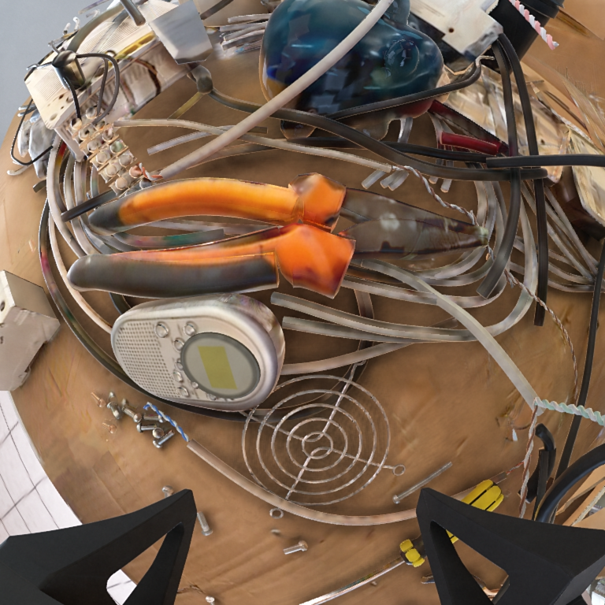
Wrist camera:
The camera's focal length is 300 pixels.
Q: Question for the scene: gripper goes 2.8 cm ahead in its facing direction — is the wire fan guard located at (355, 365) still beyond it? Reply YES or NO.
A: YES
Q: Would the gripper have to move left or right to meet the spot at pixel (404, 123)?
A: right
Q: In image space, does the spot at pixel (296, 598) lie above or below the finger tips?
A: below
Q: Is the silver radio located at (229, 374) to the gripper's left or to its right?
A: left
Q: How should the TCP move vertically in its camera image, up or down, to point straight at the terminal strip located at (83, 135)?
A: up
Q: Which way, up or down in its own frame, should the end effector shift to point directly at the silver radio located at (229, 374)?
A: up
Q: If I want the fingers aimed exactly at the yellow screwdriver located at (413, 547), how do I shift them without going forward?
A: right: 6.2 cm, down: 6.2 cm
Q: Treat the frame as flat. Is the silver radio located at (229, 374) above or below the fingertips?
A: above
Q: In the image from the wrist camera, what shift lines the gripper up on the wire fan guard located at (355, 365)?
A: right: 2.6 cm, up: 4.3 cm
